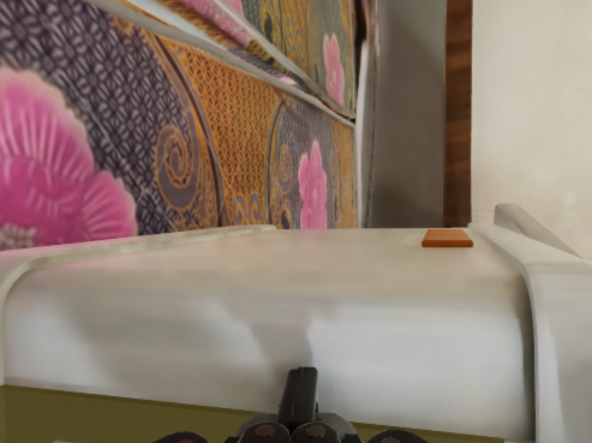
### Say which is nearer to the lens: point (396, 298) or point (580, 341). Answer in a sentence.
For point (396, 298) versus point (580, 341), closer to the camera is point (580, 341).

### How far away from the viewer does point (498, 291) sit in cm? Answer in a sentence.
From the look of it, point (498, 291) is 14.6cm from the camera.

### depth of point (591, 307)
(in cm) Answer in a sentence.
The distance from the camera to point (591, 307) is 12.8cm.

